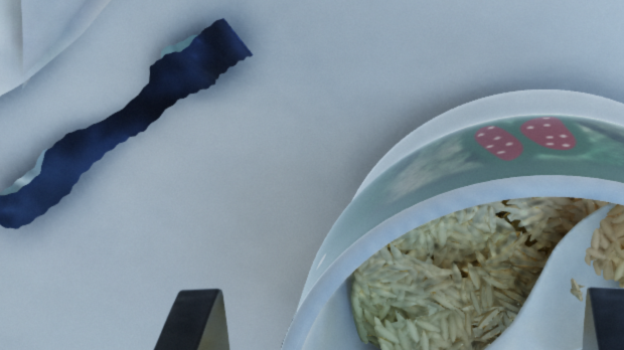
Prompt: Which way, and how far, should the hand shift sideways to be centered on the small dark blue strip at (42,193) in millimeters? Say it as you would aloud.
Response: one hundred seven millimetres to the left

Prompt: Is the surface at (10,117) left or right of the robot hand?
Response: left

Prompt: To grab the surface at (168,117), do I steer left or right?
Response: left

